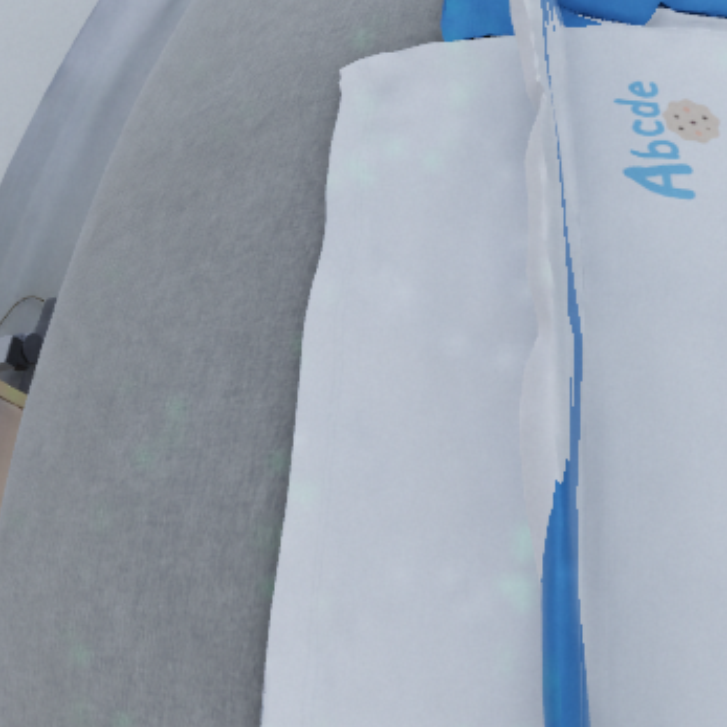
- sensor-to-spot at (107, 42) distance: 129.6 centimeters
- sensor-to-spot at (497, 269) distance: 25.3 centimeters
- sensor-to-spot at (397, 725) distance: 19.0 centimeters
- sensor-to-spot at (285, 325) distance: 28.3 centimeters
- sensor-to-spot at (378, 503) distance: 22.7 centimeters
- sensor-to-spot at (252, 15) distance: 43.1 centimeters
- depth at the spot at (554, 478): 10.5 centimeters
